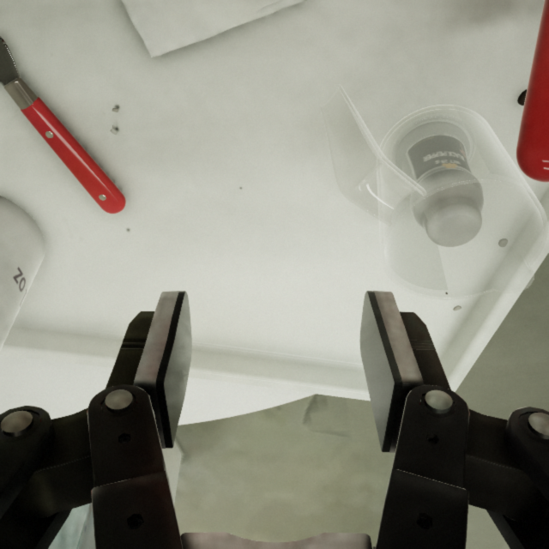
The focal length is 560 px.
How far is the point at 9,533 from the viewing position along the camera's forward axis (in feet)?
0.359

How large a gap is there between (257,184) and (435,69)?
0.413ft

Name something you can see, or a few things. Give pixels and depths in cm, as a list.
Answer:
- knife [59, 136]: 33.4 cm
- clear plastic cup [453, 141]: 28.3 cm

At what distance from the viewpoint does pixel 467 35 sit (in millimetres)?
297

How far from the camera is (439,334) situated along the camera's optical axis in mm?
466

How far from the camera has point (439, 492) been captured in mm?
88

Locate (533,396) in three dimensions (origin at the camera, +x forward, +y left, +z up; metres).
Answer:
(1.792, -0.822, -0.388)

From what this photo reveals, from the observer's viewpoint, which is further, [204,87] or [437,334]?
[437,334]

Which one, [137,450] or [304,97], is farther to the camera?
[304,97]

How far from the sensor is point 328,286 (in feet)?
1.412

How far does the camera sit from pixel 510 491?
0.108 metres

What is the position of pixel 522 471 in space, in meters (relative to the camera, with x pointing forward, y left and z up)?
(0.104, -0.046, -0.036)

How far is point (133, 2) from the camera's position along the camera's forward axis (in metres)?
0.282

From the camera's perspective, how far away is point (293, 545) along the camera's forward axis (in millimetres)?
87

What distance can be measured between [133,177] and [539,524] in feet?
1.025

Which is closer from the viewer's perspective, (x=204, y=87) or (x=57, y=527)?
(x=57, y=527)

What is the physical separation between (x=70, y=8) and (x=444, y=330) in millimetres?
351
